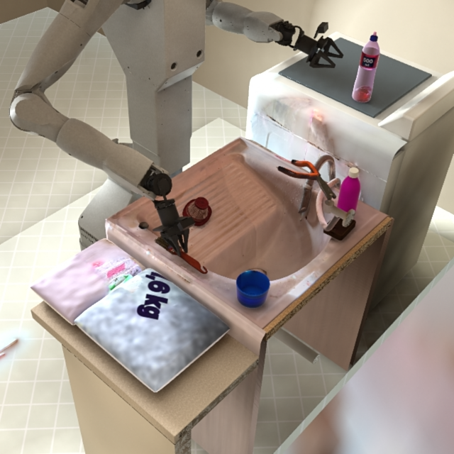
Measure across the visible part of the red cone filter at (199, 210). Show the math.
Actual size: about 9.2 cm
Opposite edges: (188, 202), (209, 219)
Apparent size = sqrt((209 - 188)^2 + (219 - 202)^2) = 27 px
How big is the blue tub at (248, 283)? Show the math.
Actual size: about 11.0 cm
Opposite edges: (253, 270), (253, 308)
Apparent size = 308 - 270 = 38 px
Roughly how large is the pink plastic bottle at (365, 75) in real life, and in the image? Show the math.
Actual size: about 22.2 cm
Opposite edges: (360, 101), (373, 41)
Apparent size = sqrt((373 - 360)^2 + (101 - 41)^2) = 61 px
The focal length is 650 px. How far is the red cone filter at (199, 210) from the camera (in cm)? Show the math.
Depth = focal length * actual size / apparent size = 650 * 9.2 / 27 = 221.5 cm
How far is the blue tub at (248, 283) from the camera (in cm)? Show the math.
Depth = focal length * actual size / apparent size = 650 * 11.0 / 38 = 188.2 cm
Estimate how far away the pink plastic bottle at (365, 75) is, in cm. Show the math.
Depth = focal length * actual size / apparent size = 650 * 22.2 / 61 = 236.6 cm
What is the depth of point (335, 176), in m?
2.38
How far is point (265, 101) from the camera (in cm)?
243.8
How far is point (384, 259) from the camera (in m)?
2.69
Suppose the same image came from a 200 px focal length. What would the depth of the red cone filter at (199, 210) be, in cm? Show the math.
Depth = focal length * actual size / apparent size = 200 * 9.2 / 27 = 68.1 cm
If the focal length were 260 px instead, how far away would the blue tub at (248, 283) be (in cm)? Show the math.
Depth = focal length * actual size / apparent size = 260 * 11.0 / 38 = 75.3 cm
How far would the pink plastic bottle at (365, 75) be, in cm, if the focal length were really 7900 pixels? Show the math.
Depth = focal length * actual size / apparent size = 7900 * 22.2 / 61 = 2875.1 cm
